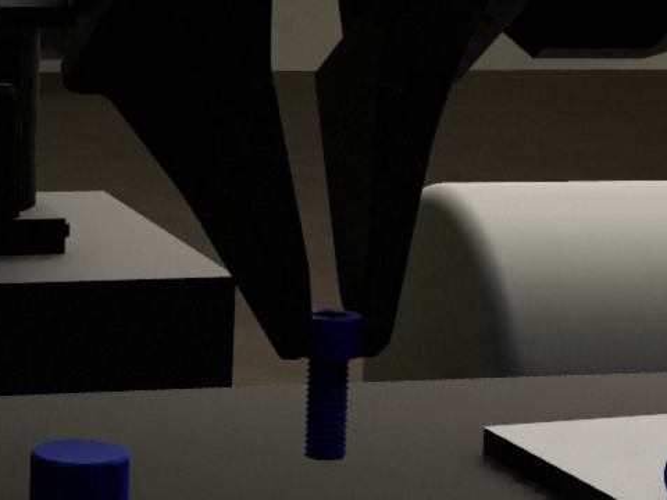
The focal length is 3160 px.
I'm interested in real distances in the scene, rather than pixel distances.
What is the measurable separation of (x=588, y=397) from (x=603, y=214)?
0.345 metres

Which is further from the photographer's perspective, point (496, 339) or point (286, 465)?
point (496, 339)

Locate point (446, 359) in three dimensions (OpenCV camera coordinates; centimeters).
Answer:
(4.0, 3.9, 111.5)

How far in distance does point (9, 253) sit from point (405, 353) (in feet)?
0.869

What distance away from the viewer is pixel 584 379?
0.792 m

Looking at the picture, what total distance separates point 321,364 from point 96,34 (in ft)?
0.253

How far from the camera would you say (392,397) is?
765 millimetres

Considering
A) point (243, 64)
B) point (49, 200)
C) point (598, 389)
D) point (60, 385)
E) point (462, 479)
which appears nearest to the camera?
point (243, 64)

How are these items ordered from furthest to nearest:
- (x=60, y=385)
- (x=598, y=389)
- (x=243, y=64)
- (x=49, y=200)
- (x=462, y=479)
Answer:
1. (x=49, y=200)
2. (x=60, y=385)
3. (x=598, y=389)
4. (x=462, y=479)
5. (x=243, y=64)

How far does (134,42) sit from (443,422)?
6.49 inches

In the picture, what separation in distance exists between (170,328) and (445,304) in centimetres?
22.6

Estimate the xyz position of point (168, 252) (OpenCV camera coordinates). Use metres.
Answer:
(-0.049, 0.001, 0.942)

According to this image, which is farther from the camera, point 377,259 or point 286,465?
point 286,465

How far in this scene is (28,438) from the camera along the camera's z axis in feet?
2.336

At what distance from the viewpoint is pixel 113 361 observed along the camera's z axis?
0.903 meters

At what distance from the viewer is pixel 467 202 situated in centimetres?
110.9

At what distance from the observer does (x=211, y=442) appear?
715 millimetres

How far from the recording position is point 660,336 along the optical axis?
1083mm

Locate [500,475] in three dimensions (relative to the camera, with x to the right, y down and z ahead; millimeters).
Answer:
(37, 50, 697)

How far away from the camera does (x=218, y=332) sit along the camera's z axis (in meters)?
0.913

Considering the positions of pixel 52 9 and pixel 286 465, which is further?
pixel 52 9

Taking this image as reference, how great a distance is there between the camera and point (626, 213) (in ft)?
3.662

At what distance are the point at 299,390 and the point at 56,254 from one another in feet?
0.597
